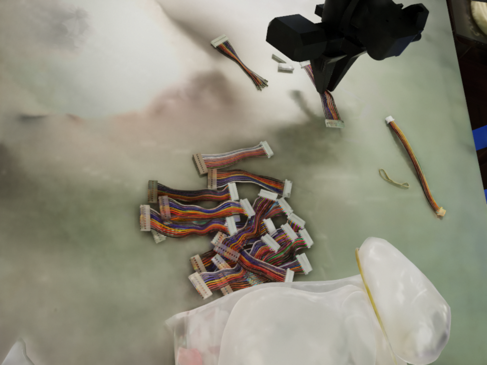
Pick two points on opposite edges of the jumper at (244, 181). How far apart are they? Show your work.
Real span ≈ 10.3 cm
Edge pixels: (207, 177), (291, 186)
Span in pixels = sqrt((291 - 207)^2 + (186 - 177)^2) = 84 px
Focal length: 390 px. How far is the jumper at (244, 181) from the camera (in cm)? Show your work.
Depth = focal length * real span / span in pixels = 390 * 10.3 / 84 = 47.8 cm
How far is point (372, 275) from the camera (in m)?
0.313
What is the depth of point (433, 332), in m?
0.300
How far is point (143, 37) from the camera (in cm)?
50.0
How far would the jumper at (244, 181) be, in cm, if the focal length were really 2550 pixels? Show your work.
Depth = focal length * real span / span in pixels = 2550 * 10.3 / 84 = 312.7 cm
